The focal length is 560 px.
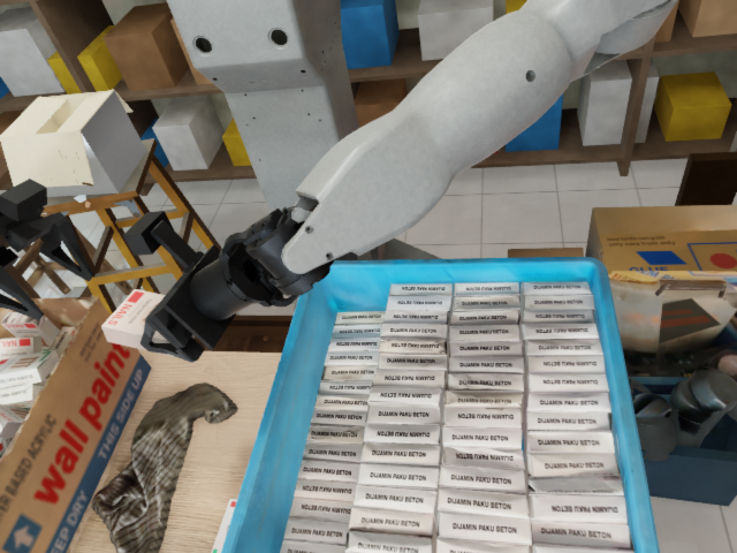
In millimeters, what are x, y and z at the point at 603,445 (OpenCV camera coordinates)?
(263, 188, 630)

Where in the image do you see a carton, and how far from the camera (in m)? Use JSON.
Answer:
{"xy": [100, 128], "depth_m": 1.500}

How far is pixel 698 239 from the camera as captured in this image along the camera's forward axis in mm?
1361

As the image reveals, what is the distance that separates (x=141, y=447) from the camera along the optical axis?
0.964 m

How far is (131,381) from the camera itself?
1.034m

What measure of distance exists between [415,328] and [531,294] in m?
0.170

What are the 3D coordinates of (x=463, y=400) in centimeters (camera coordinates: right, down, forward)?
(11.7, 15.3, 69.7)

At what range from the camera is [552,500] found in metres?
0.598

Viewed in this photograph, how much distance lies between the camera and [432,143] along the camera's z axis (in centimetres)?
50.9

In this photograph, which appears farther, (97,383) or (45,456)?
(97,383)

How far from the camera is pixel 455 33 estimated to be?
214.9cm

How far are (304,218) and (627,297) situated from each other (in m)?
1.169

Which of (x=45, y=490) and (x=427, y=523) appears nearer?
(x=427, y=523)

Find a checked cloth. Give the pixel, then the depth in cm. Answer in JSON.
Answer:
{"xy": [156, 463], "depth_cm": 94.2}

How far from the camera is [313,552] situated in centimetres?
67.0

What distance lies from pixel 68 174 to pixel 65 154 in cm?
5.0

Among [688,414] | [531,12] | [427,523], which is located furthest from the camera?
[688,414]

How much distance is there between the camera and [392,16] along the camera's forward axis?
2280mm

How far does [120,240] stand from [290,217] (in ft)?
5.668
